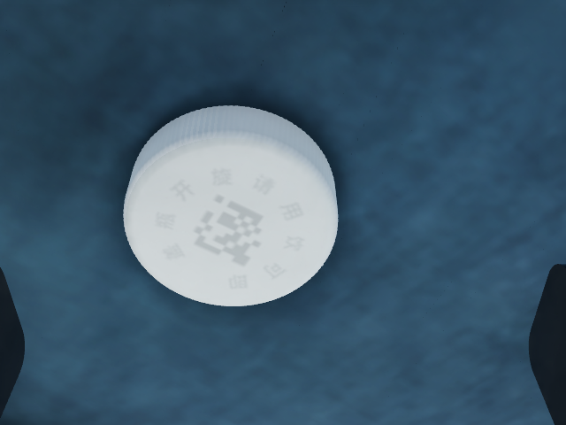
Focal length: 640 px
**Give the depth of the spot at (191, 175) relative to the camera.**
approximately 0.110 m

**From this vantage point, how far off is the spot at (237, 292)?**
approximately 0.125 m

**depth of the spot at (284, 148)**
approximately 0.108 m

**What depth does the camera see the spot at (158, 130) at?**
approximately 0.116 m

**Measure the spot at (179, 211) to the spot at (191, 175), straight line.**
approximately 0.008 m

